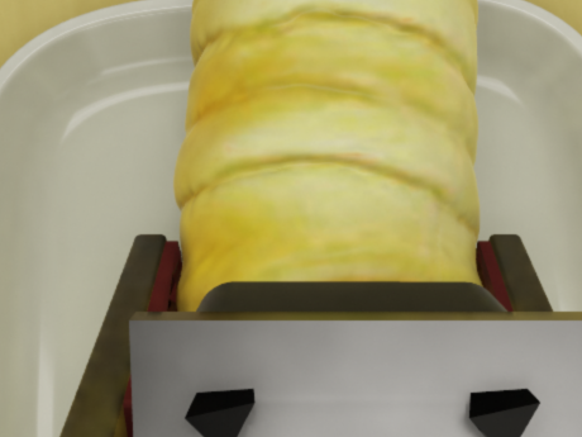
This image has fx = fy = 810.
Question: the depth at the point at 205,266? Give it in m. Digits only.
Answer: 0.128

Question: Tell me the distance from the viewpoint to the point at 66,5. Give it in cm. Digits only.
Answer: 20.5

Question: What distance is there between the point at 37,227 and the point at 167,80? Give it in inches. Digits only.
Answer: 1.8

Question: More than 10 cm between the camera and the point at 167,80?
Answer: yes

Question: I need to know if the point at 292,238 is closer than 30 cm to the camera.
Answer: yes

